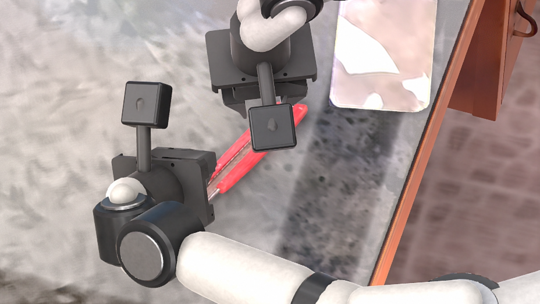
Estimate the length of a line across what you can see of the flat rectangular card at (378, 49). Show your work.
True size ≈ 10.2 cm
Endpoints: (334, 46), (433, 53)
Apparent size = √((433 − 334)² + (53 − 46)²) = 99 px
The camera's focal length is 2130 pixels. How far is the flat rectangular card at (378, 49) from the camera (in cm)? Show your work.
Depth = focal length × true size / apparent size = 2130 × 10.2 / 99 = 219.5 cm
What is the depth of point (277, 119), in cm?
199.1
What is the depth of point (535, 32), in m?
2.612
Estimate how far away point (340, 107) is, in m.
2.172
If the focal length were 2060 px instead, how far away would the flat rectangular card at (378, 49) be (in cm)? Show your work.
Depth = focal length × true size / apparent size = 2060 × 10.2 / 99 = 212.2 cm
